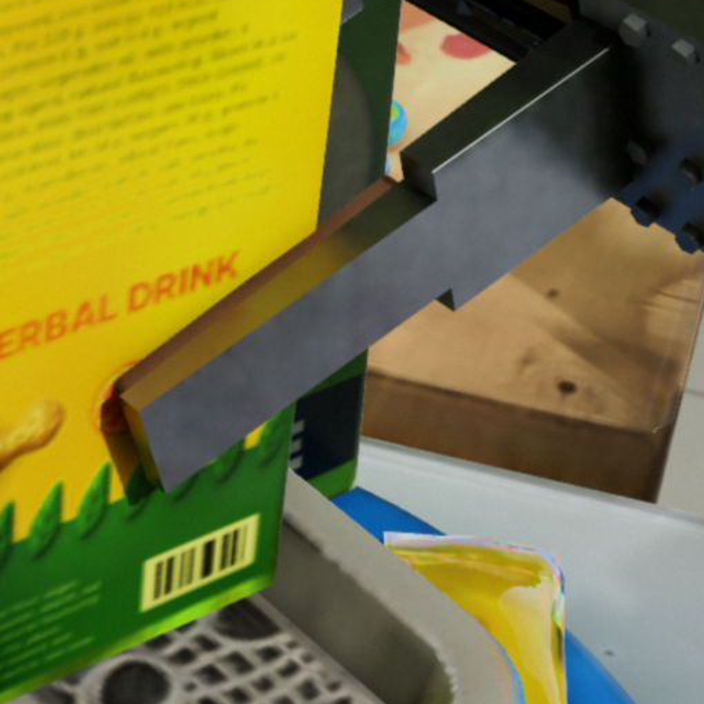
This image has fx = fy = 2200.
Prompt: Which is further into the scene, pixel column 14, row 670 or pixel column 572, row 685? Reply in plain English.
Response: Between pixel column 14, row 670 and pixel column 572, row 685, the more distant from the lens is pixel column 572, row 685.

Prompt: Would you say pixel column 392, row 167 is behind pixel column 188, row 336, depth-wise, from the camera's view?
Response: yes

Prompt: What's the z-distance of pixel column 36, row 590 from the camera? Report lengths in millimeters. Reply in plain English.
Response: The depth of pixel column 36, row 590 is 275 mm.

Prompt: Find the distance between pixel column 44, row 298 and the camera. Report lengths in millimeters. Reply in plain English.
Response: The camera depth at pixel column 44, row 298 is 250 mm.

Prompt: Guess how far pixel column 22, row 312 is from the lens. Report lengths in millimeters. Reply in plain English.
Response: The camera depth at pixel column 22, row 312 is 248 mm.

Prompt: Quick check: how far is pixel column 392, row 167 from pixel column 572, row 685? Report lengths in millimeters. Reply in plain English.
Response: Measured point to point, pixel column 392, row 167 and pixel column 572, row 685 are 279 mm apart.

